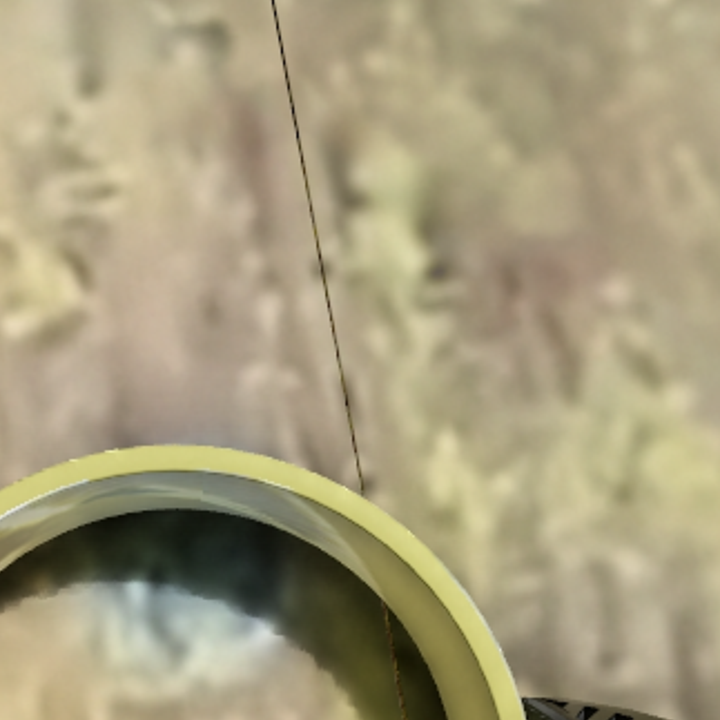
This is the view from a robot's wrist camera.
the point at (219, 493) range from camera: 4.8 in
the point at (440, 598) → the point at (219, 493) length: 0.8 in
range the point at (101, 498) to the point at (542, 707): 1.5 in
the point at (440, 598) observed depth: 4.4 in
